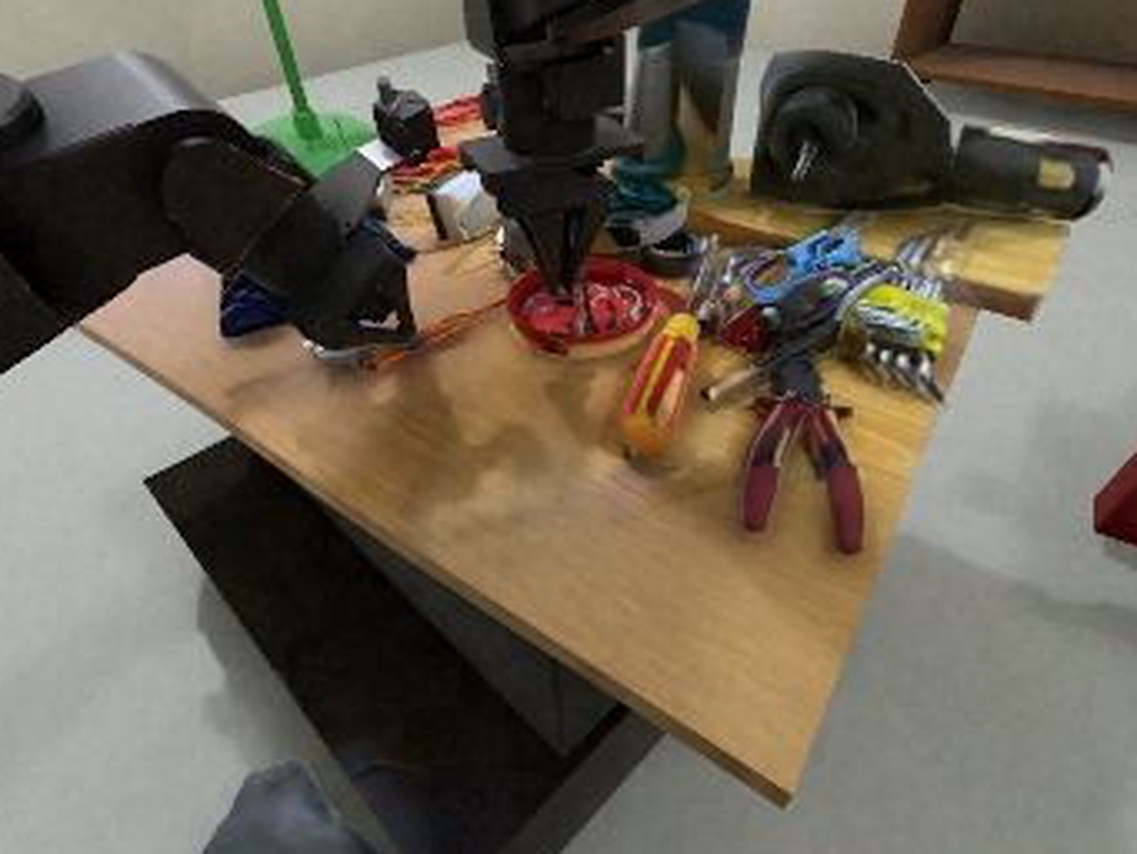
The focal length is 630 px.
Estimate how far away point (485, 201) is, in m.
0.594
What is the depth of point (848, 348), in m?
0.426
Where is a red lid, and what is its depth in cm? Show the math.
Location: (521, 298)
Opposite edges: (507, 306), (656, 306)
Size in the image = 656 − 507 = 149 px
Real size ≈ 11.3 cm
Depth = focal length × real size ÷ size in the image = 630 × 11.3 ÷ 149 = 47.8 cm
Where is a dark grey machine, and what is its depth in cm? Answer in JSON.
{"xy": [828, 151], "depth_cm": 50.9}
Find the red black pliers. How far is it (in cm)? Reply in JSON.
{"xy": [845, 485], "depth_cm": 32.4}
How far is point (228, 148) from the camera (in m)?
0.256
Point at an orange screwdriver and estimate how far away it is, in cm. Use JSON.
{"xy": [385, 351], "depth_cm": 43.3}
